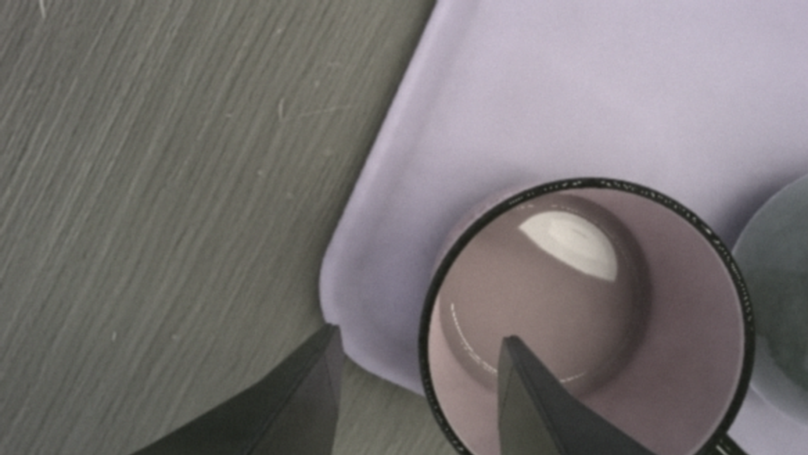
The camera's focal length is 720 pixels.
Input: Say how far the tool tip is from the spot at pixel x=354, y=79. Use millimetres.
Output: 147
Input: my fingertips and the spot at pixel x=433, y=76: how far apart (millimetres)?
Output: 138
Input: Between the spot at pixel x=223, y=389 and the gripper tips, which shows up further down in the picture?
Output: the spot at pixel x=223, y=389
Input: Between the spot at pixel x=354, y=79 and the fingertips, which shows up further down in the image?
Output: the fingertips
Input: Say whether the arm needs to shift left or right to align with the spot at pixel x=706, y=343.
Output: right
